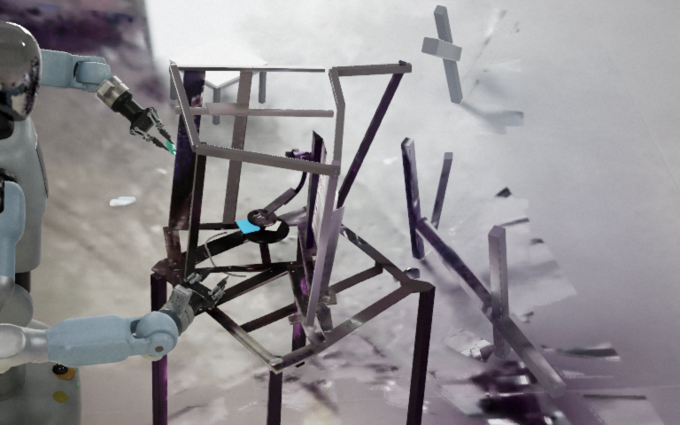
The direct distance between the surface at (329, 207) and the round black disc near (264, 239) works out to 0.47 m.
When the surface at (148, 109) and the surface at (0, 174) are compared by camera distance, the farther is the surface at (148, 109).
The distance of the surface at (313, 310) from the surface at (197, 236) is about 0.34 m.
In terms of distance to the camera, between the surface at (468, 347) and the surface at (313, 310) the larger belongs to the surface at (468, 347).
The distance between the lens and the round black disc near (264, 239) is 4.63 m.
